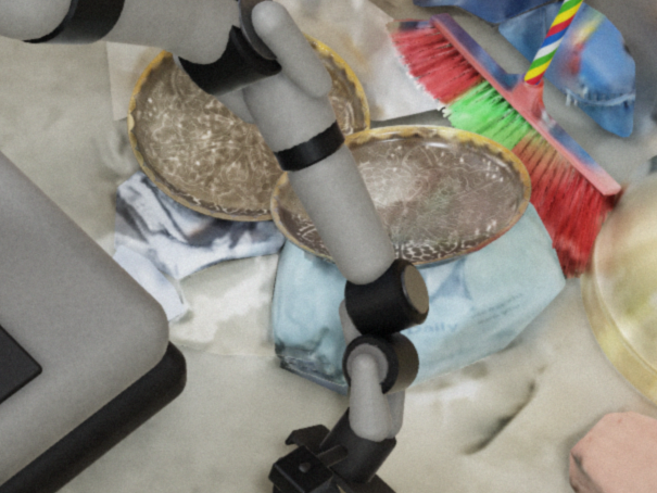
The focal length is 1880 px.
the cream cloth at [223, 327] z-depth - 6 feet.
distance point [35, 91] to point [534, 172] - 2 feet.
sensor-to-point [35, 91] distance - 7 feet.
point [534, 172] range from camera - 7 feet.
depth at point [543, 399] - 6 feet.
